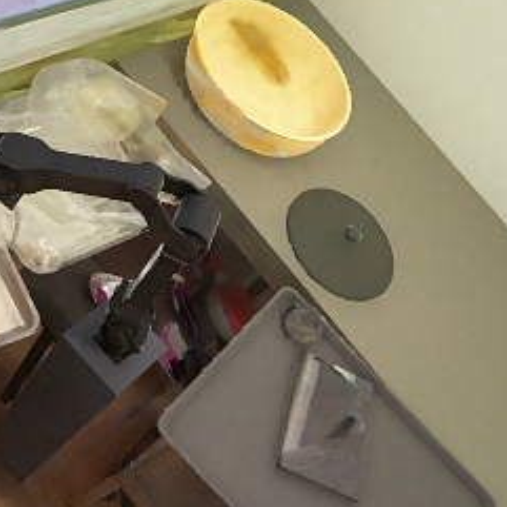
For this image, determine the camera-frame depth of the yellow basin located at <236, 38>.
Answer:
About 1.59 meters
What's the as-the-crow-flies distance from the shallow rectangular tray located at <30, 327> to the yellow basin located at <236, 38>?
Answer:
About 0.92 meters
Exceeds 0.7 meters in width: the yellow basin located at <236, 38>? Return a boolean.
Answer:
False
